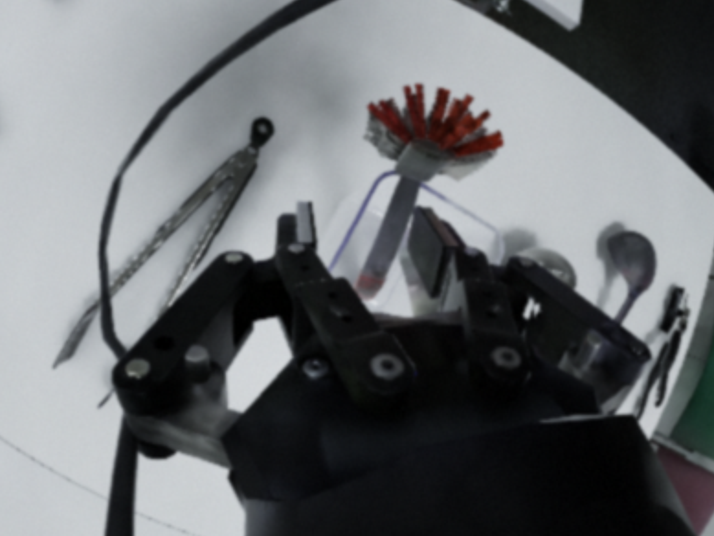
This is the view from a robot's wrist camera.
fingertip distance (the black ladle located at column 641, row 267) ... 44.6 cm
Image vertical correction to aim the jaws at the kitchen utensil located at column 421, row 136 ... up
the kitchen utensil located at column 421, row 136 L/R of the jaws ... right
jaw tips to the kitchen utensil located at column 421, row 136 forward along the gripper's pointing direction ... 4.2 cm
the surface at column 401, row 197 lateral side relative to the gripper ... right
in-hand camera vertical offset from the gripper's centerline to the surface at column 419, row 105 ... up: 4.2 cm
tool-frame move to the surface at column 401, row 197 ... right: 4.1 cm / down: 2.2 cm / forward: 8.4 cm
